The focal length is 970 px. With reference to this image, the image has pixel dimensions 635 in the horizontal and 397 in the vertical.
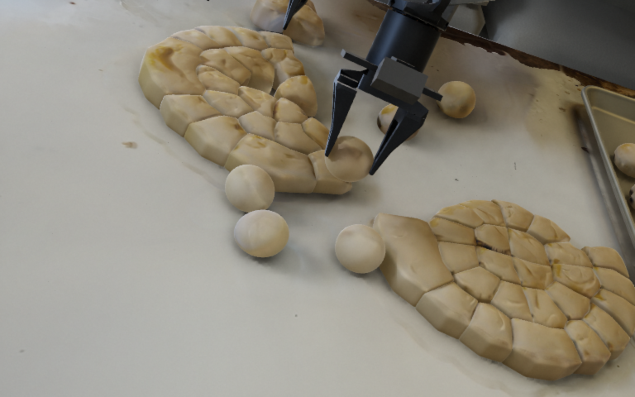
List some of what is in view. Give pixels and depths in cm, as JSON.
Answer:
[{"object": "heap dough portion", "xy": [199, 41], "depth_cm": 112.6}]

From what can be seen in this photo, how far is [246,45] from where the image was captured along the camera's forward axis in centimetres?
116.3

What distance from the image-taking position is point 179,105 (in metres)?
1.038

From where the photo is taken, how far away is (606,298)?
1073 millimetres

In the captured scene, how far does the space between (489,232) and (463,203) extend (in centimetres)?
6.0

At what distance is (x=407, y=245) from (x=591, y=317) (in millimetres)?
217

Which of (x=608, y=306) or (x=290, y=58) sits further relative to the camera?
(x=290, y=58)

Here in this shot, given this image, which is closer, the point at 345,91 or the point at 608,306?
the point at 345,91

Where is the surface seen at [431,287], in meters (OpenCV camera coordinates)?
(0.114, 0.089, 0.979)

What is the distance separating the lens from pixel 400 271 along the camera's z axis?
3.227 ft

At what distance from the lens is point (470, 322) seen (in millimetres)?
968

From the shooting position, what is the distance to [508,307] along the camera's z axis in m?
0.997

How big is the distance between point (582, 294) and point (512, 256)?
0.088 meters

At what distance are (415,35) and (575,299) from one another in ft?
1.137

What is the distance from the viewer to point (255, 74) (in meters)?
1.137

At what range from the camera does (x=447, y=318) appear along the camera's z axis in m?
0.965

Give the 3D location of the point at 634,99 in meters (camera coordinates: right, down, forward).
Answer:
(0.468, -0.146, 1.439)

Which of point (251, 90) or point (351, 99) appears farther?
point (251, 90)
